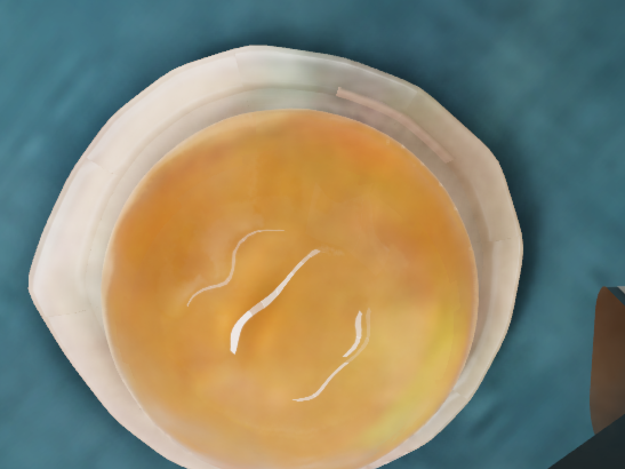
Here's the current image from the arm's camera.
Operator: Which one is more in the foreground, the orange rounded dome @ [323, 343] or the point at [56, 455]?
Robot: orange rounded dome @ [323, 343]
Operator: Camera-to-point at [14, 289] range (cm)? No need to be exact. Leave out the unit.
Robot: 22
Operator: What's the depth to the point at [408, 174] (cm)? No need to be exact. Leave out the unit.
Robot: 19
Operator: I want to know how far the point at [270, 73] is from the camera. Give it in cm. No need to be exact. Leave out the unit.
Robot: 20
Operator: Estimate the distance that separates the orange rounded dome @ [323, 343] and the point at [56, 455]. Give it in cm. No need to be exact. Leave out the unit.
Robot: 8
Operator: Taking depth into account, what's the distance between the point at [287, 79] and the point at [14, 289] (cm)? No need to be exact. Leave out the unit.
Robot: 7
